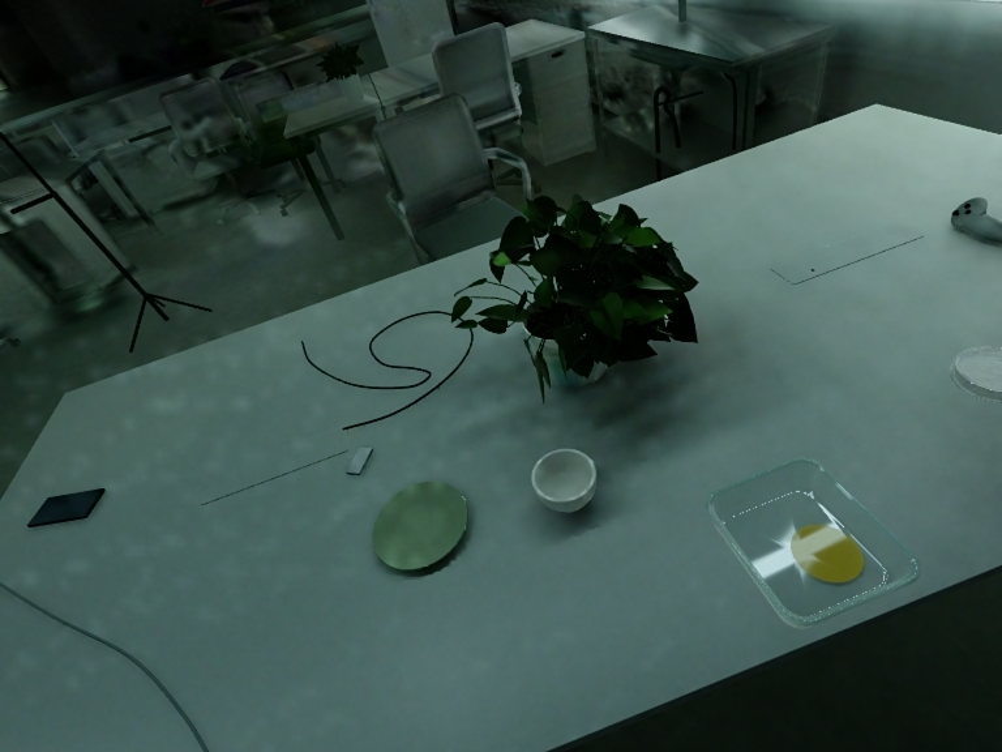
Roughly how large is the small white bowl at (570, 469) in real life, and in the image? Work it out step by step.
Actual span ≈ 9.6 cm
Opposite edges: (531, 481), (596, 481)
Span in the image = 596 − 531 = 65 px
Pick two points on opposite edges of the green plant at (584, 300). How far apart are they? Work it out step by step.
Actual span ≈ 28.8 cm
Opposite edges: (532, 362), (649, 227)
Span in the image = √((649 − 532)² + (362 − 227)²) = 179 px
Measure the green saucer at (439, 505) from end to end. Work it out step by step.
Actual span ≈ 15.8 cm
Opposite edges: (377, 554), (463, 497)
Span in the image = √((463 − 377)² + (554 − 497)²) = 103 px
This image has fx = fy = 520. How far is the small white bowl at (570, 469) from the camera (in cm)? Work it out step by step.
Distance from the camera = focal length × actual span ÷ span in the image = 520 × 9.6 ÷ 65 = 76.8 cm
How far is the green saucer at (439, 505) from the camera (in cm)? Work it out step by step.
Distance from the camera = focal length × actual span ÷ span in the image = 520 × 15.8 ÷ 103 = 79.8 cm
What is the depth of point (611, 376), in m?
0.989
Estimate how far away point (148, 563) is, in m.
0.922
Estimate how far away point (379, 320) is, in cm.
133.8
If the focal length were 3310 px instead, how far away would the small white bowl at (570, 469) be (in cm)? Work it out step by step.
Distance from the camera = focal length × actual span ÷ span in the image = 3310 × 9.6 ÷ 65 = 488.9 cm
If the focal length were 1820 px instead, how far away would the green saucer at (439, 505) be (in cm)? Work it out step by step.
Distance from the camera = focal length × actual span ÷ span in the image = 1820 × 15.8 ÷ 103 = 279.2 cm
